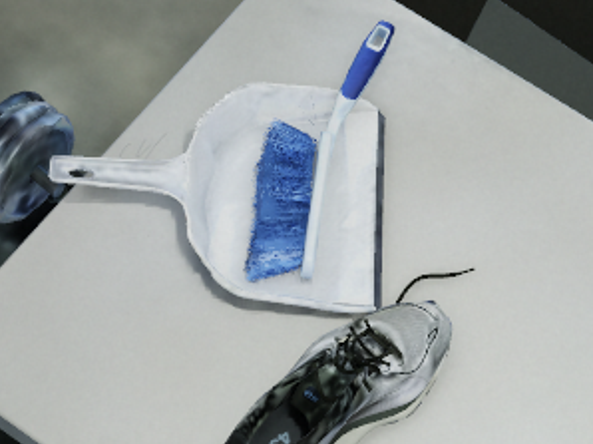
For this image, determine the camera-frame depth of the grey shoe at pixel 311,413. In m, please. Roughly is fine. 1.7 m
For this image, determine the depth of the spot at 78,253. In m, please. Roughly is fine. 1.9 m
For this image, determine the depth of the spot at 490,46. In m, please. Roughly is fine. 2.9 m
